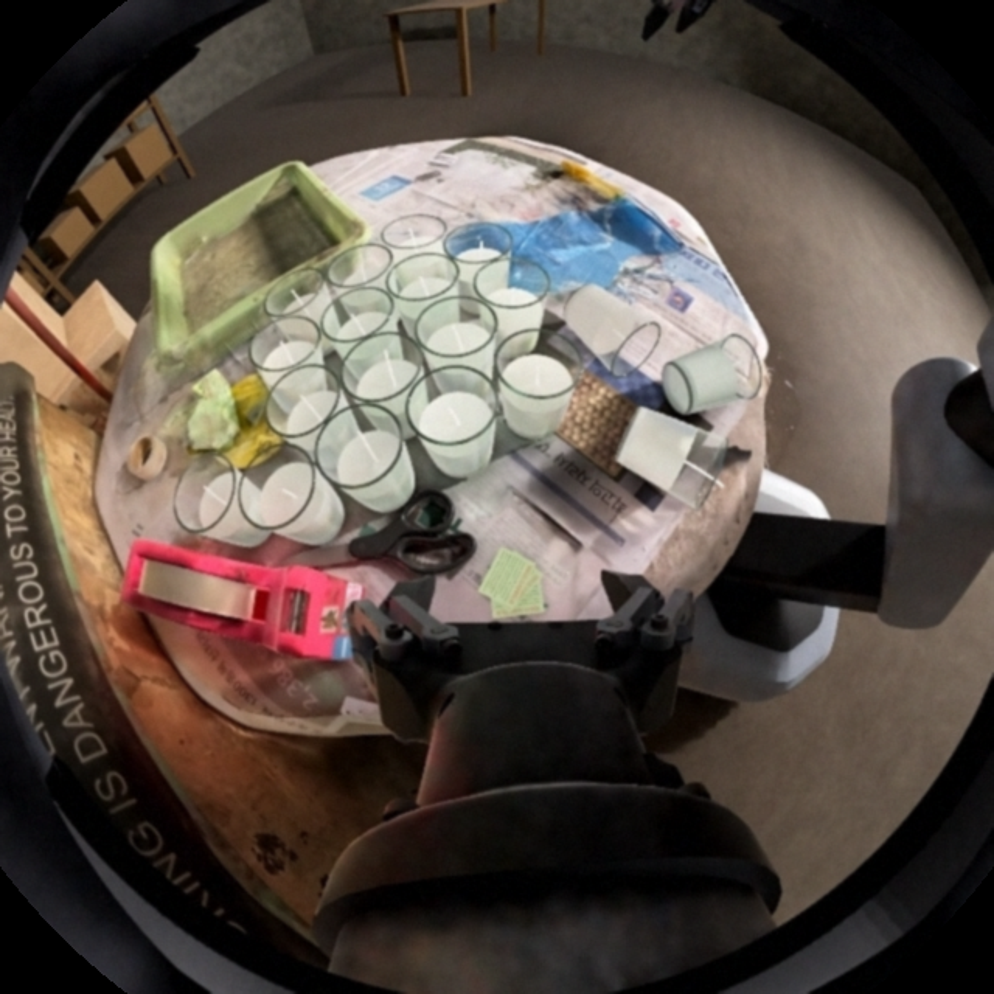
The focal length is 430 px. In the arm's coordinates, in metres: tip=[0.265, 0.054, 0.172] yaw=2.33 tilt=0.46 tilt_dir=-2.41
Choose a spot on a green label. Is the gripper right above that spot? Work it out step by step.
Green label: at (505, 569)
Spot straight below the gripper: (514, 594)
Offset right in the picture ≈ -0.007 m
Offset up in the picture ≈ 0.020 m
Picture right, in the arm's axes = (cos(yaw), sin(yaw)) = (cos(2.33), sin(2.33)) = (-0.688, 0.725)
Picture up, in the arm's axes = (-sin(yaw), cos(yaw)) = (-0.725, -0.688)
Move = offset right · picture right + offset up · picture up = -0.007 · (-0.688, 0.725) + 0.020 · (-0.725, -0.688) = (-0.010, -0.019) m
Goal = tip + move = (0.265, 0.054) + (-0.010, -0.019) = (0.255, 0.035) m
Distance to move = √((-0.010)² + (-0.019)²) = 0.021 m
Lined up (within 0.02 m)? 0.021 ≥ 0.02, so no
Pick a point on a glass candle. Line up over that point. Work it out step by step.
Glass candle: at (685, 379)
Spot straight below the gripper: (514, 594)
Offset right in the picture ≈ 0.162 m
Offset up in the picture ≈ 0.175 m
Picture right, in the arm's axes = (cos(yaw), sin(yaw)) = (cos(2.33), sin(2.33)) = (-0.688, 0.725)
Picture up, in the arm's axes = (-sin(yaw), cos(yaw)) = (-0.725, -0.688)
Move = offset right · picture right + offset up · picture up = 0.162 · (-0.688, 0.725) + 0.175 · (-0.725, -0.688) = (-0.238, -0.003) m
Goal = tip + move = (0.265, 0.054) + (-0.238, -0.003) = (0.027, 0.051) m
Distance to move = √((-0.238)² + (-0.003)²) = 0.238 m
Lined up before moving (within 0.02 m)? 0.238 ≥ 0.02, so no
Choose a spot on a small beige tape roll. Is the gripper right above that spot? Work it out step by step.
Small beige tape roll: at (139, 471)
Spot straight below the gripper: (514, 594)
Offset right in the picture ≈ -0.421 m
Offset up in the picture ≈ 0.122 m
Picture right, in the arm's axes = (cos(yaw), sin(yaw)) = (cos(2.33), sin(2.33)) = (-0.688, 0.725)
Picture up, in the arm's axes = (-sin(yaw), cos(yaw)) = (-0.725, -0.688)
Move = offset right · picture right + offset up · picture up = -0.421 · (-0.688, 0.725) + 0.122 · (-0.725, -0.688) = (0.201, -0.389) m
Goal = tip + move = (0.265, 0.054) + (0.201, -0.389) = (0.466, -0.335) m
Distance to move = √(0.201² + (-0.389)²) = 0.438 m
Lined up (within 0.02 m)? 0.438 ≥ 0.02, so no
